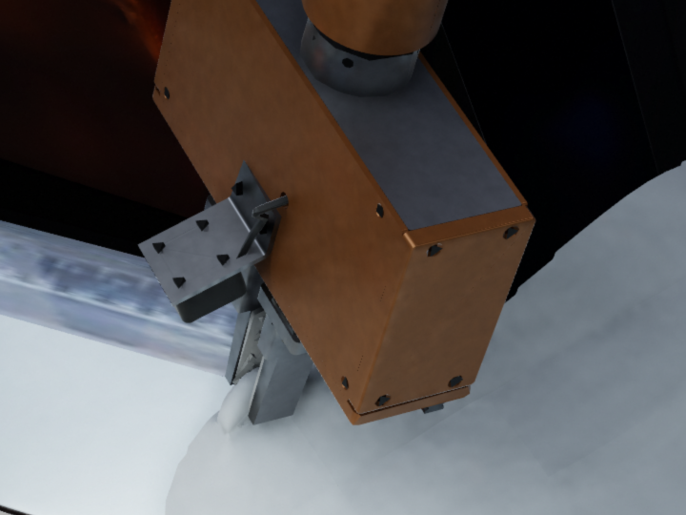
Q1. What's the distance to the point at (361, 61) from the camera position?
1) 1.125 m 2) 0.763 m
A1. 2) 0.763 m

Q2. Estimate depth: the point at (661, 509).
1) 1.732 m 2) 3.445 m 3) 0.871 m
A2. 3) 0.871 m

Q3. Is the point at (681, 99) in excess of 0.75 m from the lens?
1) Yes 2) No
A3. 1) Yes

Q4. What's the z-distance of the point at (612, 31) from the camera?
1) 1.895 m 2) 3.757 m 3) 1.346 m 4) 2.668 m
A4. 1) 1.895 m

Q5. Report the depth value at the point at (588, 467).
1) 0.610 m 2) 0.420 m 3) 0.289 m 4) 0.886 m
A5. 4) 0.886 m

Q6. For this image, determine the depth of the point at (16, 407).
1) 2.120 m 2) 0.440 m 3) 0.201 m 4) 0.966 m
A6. 4) 0.966 m

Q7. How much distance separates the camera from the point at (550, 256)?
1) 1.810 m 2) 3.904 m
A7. 1) 1.810 m

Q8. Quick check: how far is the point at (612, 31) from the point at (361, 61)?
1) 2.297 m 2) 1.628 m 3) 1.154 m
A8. 3) 1.154 m

